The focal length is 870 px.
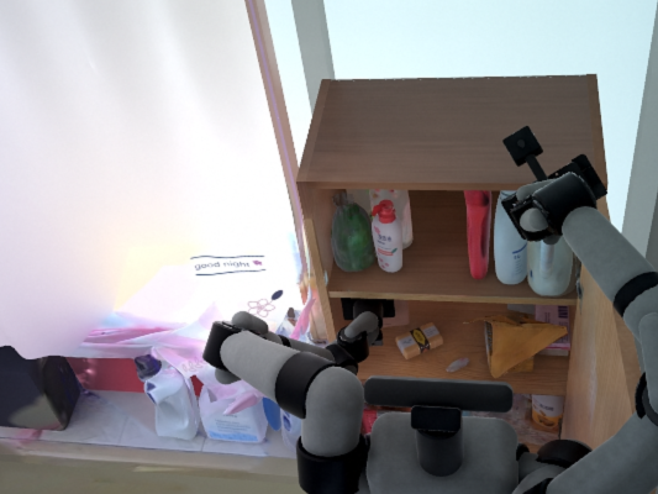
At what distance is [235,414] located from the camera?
2.041 m

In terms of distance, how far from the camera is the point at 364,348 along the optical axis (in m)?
1.611

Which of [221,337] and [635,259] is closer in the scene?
[635,259]

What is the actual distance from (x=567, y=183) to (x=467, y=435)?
13.99 inches

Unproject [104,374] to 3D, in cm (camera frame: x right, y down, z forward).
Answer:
(-57.3, 32.6, 221.3)

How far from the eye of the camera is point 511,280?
1.600m

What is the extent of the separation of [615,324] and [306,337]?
82.4cm

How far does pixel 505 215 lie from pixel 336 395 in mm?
550

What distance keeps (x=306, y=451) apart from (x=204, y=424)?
98.7 cm

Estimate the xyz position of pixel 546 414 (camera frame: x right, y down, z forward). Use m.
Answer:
(0.492, 0.379, 1.981)

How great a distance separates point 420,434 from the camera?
1069 millimetres

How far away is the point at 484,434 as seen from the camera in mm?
1155

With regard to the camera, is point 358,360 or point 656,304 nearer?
point 656,304

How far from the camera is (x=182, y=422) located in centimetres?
210.6

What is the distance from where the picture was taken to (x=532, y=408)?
2023 millimetres

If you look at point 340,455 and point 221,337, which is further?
point 221,337

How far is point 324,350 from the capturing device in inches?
60.84
